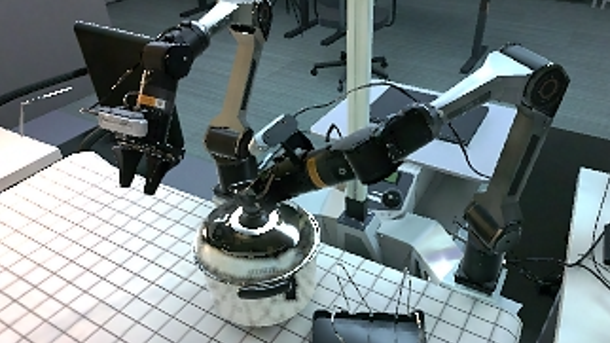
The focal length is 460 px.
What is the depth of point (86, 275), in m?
0.908
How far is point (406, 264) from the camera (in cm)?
114.1
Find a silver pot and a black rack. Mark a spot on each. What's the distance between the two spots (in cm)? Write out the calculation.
Silver pot: pixel (256, 307), depth ~ 77.6 cm
Black rack: pixel (385, 342), depth ~ 79.4 cm
Gap in the image plane ~ 23.0 cm
Depth gap = 79.4 - 77.6 = 1.8 cm
Total distance = sqrt(gap in the image plane**2 + depth gap**2) = sqrt(23.0**2 + 1.8**2) = 23.1 cm
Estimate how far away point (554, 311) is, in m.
1.417
